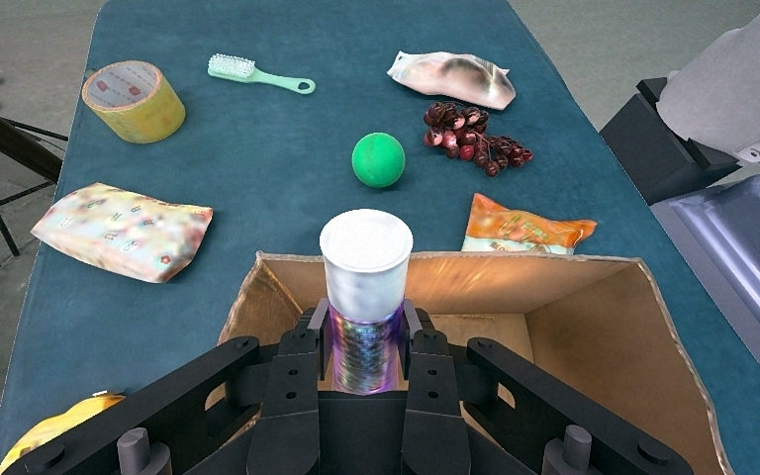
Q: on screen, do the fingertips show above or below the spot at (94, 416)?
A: Above
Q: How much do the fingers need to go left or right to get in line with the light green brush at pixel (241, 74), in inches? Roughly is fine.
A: Left 7 in
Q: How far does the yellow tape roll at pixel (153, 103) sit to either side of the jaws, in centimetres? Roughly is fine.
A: Left 26 cm
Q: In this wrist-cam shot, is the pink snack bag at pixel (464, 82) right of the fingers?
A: Yes
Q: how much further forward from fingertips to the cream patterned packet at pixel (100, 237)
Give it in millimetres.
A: About 164 mm
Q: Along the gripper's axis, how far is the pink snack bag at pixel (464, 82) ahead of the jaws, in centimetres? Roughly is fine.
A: About 31 cm
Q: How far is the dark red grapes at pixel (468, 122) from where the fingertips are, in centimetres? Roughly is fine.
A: About 30 cm
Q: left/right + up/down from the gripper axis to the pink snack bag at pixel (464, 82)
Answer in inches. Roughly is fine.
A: Right 5 in; up 8 in
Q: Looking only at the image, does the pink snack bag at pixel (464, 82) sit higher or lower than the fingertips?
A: Higher
